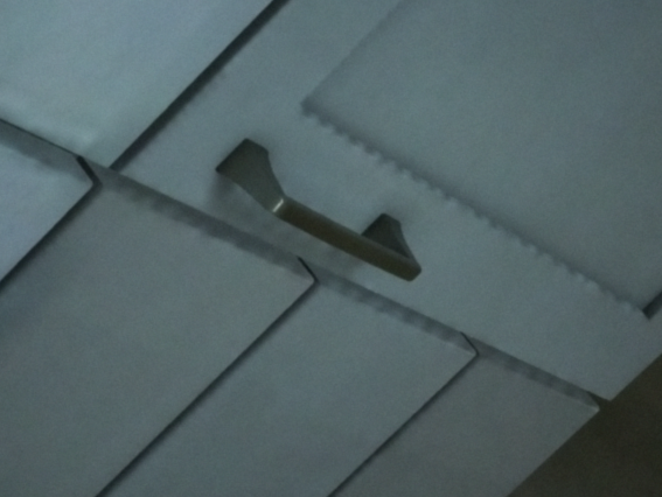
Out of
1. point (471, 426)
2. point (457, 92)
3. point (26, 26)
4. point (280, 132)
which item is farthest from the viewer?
point (471, 426)

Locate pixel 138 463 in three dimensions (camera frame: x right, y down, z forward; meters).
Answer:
(-0.092, 0.102, 1.014)

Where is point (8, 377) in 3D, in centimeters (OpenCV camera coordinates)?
(-13.4, 5.4, 88.6)

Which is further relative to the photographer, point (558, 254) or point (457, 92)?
point (558, 254)

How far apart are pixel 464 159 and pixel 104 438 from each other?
0.694 ft

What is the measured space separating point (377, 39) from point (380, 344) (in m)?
0.237

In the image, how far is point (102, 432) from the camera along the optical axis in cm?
96.8

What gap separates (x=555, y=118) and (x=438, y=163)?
7.2 cm

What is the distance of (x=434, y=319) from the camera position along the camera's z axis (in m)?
1.090

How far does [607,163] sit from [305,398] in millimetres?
197

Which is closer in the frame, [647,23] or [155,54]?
[155,54]

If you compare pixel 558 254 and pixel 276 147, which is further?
pixel 558 254

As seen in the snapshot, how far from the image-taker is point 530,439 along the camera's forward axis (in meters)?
1.296

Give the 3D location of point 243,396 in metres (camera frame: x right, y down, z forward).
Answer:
(-0.042, 0.071, 1.026)

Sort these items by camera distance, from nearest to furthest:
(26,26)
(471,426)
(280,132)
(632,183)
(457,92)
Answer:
(26,26), (280,132), (457,92), (632,183), (471,426)

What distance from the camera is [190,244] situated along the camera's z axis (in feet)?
2.934

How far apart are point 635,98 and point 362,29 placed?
0.823ft

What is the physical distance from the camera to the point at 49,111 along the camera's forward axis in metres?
0.769

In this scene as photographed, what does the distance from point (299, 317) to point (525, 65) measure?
0.158 metres

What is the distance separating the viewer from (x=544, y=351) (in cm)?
120.8

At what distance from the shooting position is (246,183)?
33.78 inches

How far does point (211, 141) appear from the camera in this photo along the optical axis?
0.846m

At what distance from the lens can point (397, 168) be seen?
0.956 m
